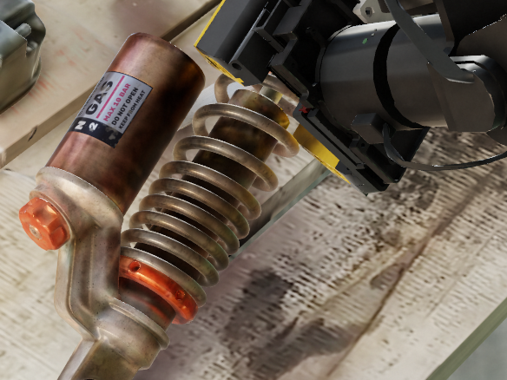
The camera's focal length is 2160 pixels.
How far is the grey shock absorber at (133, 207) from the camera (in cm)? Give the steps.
Actual size ≈ 11.3 cm
Edge pixels: (51, 156), (228, 265)
Apparent size = sqrt((228 - 51)^2 + (265 - 156)^2) = 208 px
Depth = focal length * actual size / apparent size = 2160 * 11.3 / 208 = 117.3 cm
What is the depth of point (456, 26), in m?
1.022
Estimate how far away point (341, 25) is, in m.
1.136
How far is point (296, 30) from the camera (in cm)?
111.8
